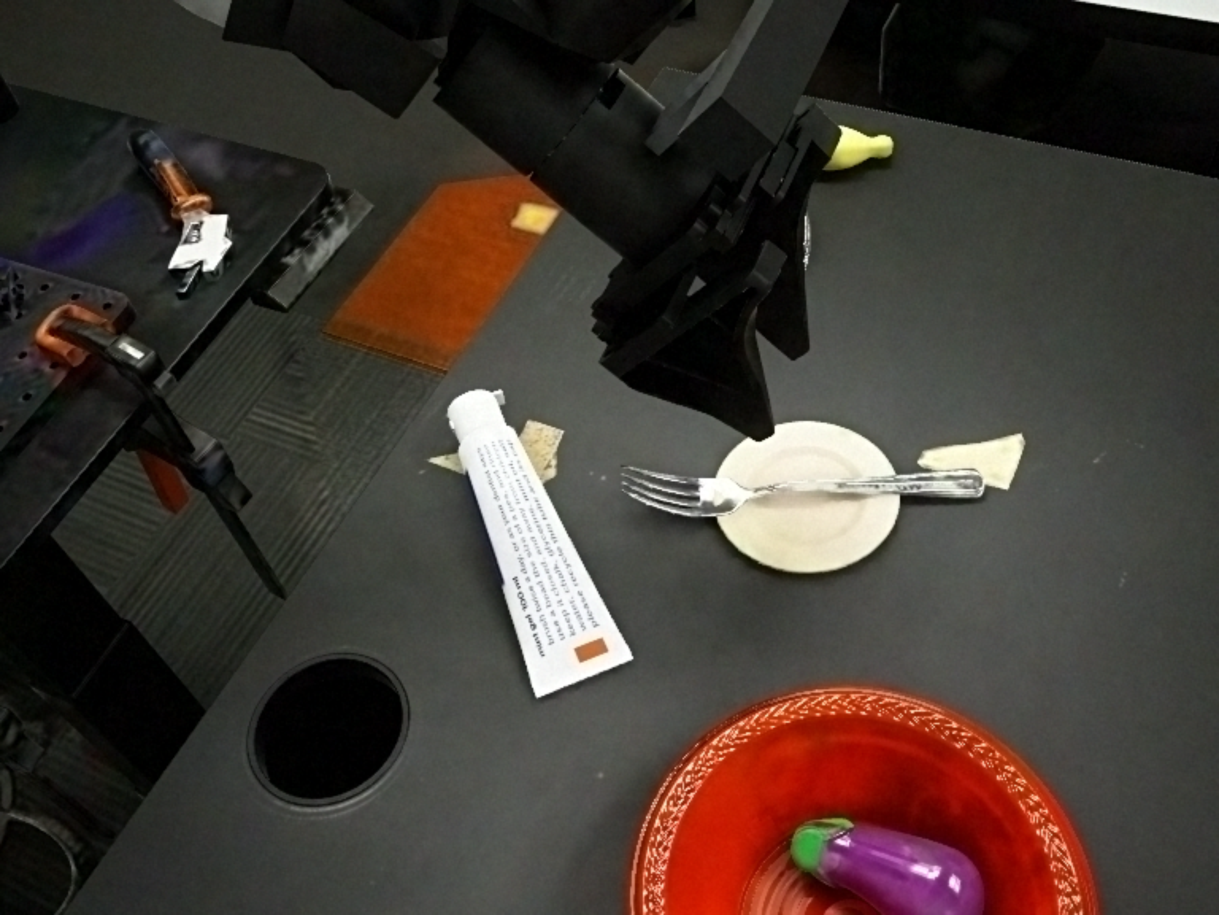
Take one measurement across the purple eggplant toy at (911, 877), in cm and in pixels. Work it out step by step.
True size ~ 7.8 cm
Edges: (790, 850), (983, 894)
Apparent size = sqrt((983 - 790)**2 + (894 - 850)**2) = 198 px
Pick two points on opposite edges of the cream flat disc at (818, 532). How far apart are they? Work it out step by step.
True size ~ 8.5 cm
Edges: (722, 532), (890, 532)
Apparent size = 890 - 722 = 168 px
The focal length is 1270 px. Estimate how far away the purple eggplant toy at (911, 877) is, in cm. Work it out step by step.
Distance = focal length * true size / apparent size = 1270 * 7.8 / 198 = 50.0 cm
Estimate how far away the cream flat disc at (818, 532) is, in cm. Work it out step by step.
Distance = focal length * true size / apparent size = 1270 * 8.5 / 168 = 64.3 cm
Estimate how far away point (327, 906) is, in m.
0.563
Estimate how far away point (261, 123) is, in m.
2.157
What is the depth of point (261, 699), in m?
0.630
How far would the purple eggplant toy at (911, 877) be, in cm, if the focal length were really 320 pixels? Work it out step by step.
Distance = focal length * true size / apparent size = 320 * 7.8 / 198 = 12.6 cm
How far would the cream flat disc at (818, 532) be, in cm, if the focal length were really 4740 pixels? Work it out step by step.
Distance = focal length * true size / apparent size = 4740 * 8.5 / 168 = 239.8 cm
